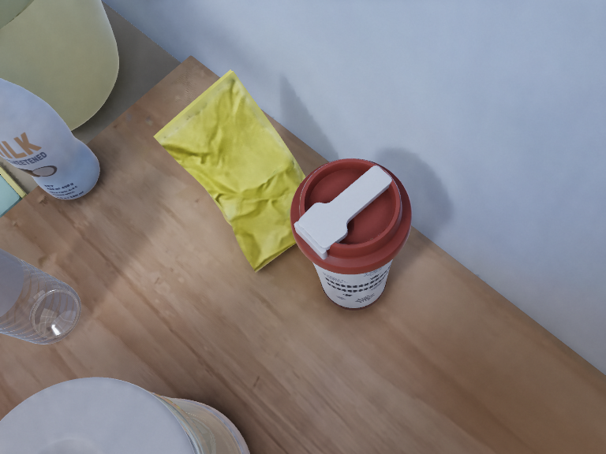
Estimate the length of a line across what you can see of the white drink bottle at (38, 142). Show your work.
Physical size ≈ 6.5 cm
Edge pixels: (18, 168), (59, 116)
Size in pixels = √((59 - 18)² + (168 - 116)²) = 66 px
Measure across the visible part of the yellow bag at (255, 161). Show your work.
Physical size ≈ 7.9 cm
Edge pixels: (210, 195), (283, 141)
Size in pixels = √((283 - 210)² + (195 - 141)²) = 91 px
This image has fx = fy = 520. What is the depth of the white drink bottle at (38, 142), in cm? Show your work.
Depth = focal length × physical size / size in pixels = 520 × 6.5 / 66 = 51.2 cm
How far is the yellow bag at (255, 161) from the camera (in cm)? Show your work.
Depth = focal length × physical size / size in pixels = 520 × 7.9 / 91 = 45.1 cm
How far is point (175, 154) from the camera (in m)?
0.43
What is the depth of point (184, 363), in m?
0.51
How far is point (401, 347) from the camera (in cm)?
49.5
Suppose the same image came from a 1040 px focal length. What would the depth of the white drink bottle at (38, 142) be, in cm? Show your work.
Depth = focal length × physical size / size in pixels = 1040 × 6.5 / 66 = 102.4 cm
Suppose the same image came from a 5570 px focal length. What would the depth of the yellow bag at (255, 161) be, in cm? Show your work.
Depth = focal length × physical size / size in pixels = 5570 × 7.9 / 91 = 483.5 cm
